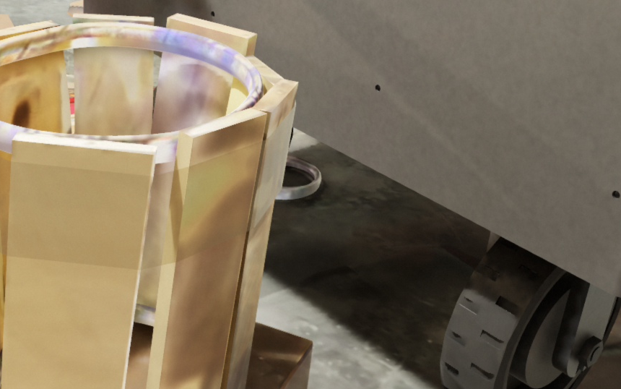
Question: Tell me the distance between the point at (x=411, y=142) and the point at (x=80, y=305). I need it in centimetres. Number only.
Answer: 24.7

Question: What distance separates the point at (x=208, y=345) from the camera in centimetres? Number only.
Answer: 48.8

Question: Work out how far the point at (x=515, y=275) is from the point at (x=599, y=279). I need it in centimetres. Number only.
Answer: 9.5

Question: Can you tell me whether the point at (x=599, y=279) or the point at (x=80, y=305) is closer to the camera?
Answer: point at (x=80, y=305)

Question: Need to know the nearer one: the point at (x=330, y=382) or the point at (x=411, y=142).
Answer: point at (x=411, y=142)

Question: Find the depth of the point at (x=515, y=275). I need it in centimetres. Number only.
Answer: 61.2

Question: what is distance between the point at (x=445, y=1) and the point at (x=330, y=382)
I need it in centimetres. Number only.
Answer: 33.9

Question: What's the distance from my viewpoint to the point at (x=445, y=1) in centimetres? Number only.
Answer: 54.7

